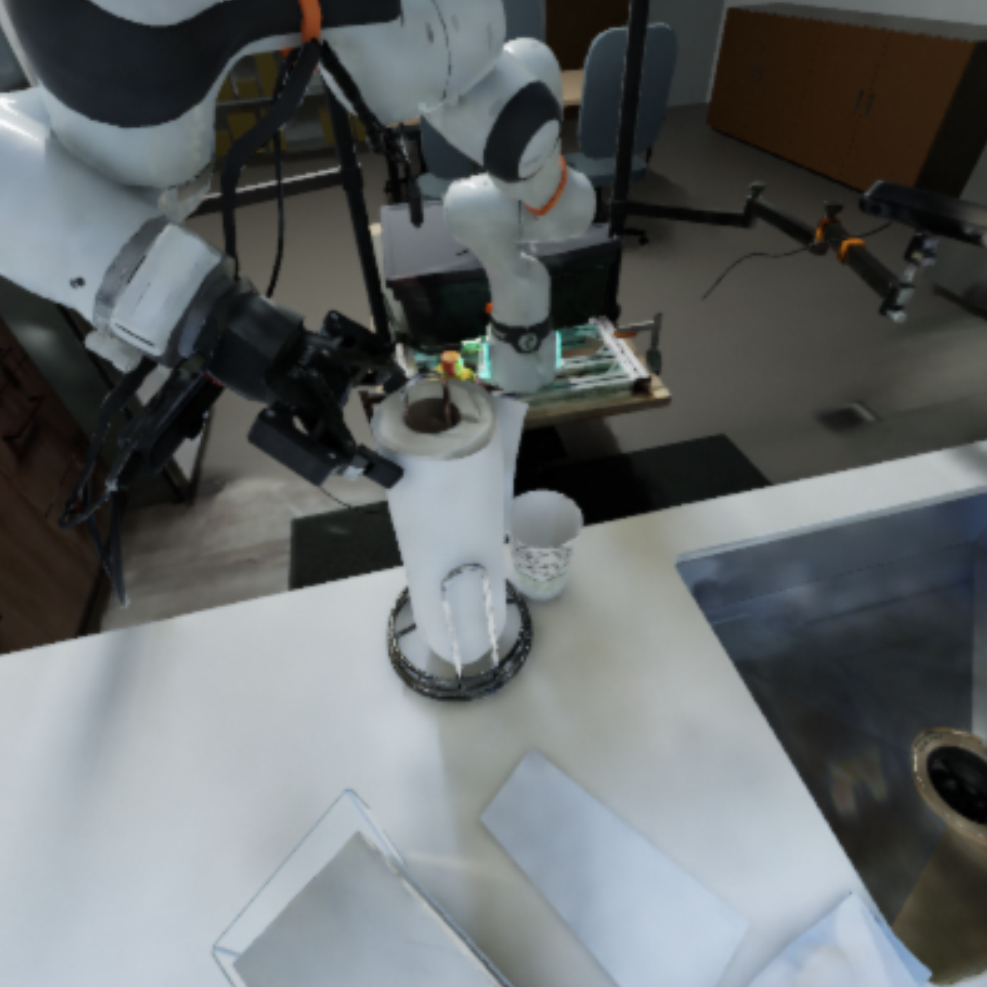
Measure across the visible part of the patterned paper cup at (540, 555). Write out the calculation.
Physical size ~ 12.9 cm
Opposite edges: (534, 598), (550, 491)
Apparent size = sqrt((550 - 534)**2 + (598 - 491)**2) = 108 px
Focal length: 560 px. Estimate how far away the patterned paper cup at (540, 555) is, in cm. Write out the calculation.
Depth = focal length * physical size / apparent size = 560 * 12.9 / 108 = 66.9 cm
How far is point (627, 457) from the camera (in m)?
2.11
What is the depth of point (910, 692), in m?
0.74
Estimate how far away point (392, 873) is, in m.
0.34
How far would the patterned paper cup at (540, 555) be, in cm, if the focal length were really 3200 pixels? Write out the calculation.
Depth = focal length * physical size / apparent size = 3200 * 12.9 / 108 = 382.2 cm
